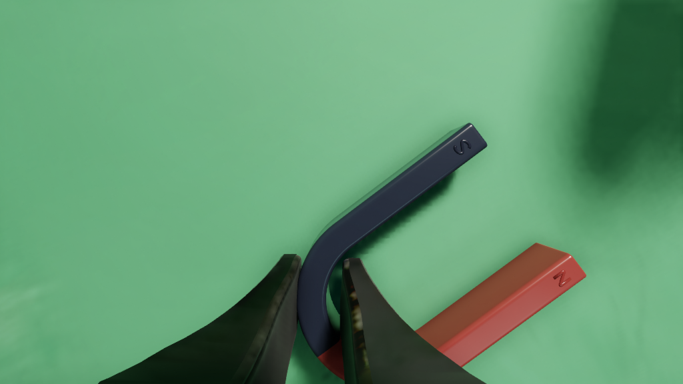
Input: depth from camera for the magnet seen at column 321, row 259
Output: 10.8 centimetres
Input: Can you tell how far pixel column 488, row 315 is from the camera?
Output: 10.9 centimetres
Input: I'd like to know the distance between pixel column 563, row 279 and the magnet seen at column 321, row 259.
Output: 7.2 centimetres
